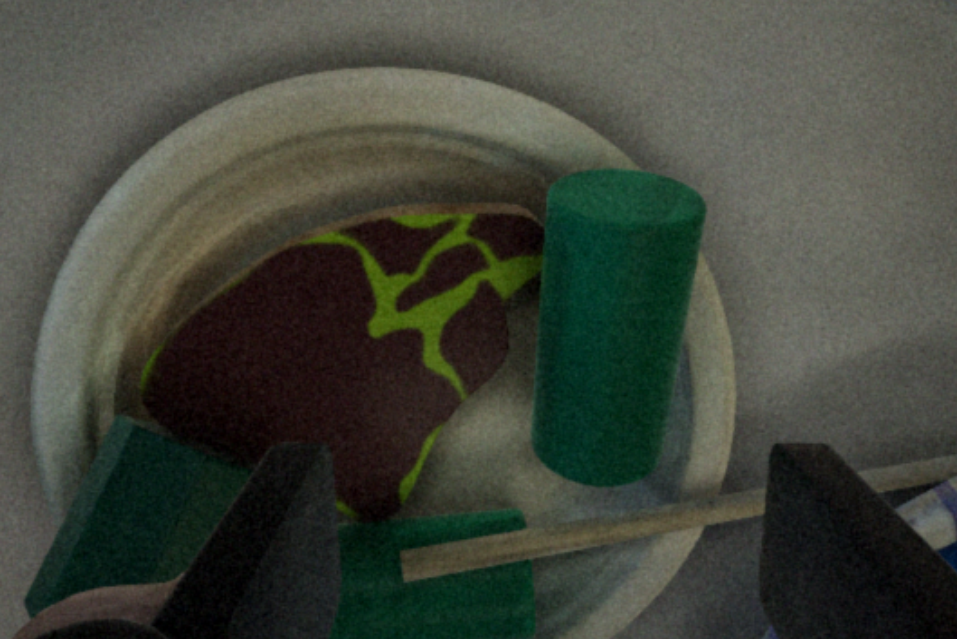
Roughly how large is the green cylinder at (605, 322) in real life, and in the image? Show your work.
Actual span: about 6.5 cm
Opposite edges: (576, 483), (633, 170)
Span in the image = sqrt((633 - 576)^2 + (483 - 170)^2) = 318 px
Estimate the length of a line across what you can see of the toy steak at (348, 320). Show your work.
Actual span: about 5.3 cm
Opposite edges: (259, 257), (462, 401)
Span in the image = sqrt((462 - 259)^2 + (401 - 257)^2) = 249 px
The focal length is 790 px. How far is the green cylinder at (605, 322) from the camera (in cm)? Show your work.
Distance from the camera = focal length * actual span / span in the image = 790 * 6.5 / 318 = 16.1 cm
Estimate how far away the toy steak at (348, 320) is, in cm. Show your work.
Distance from the camera = focal length * actual span / span in the image = 790 * 5.3 / 249 = 16.8 cm
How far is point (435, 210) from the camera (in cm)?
16.4
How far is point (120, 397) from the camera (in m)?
0.172
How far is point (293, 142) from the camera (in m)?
0.155
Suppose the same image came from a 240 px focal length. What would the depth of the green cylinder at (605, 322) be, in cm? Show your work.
Distance from the camera = focal length * actual span / span in the image = 240 * 6.5 / 318 = 4.9 cm
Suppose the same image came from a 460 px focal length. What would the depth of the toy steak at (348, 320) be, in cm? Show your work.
Distance from the camera = focal length * actual span / span in the image = 460 * 5.3 / 249 = 9.8 cm
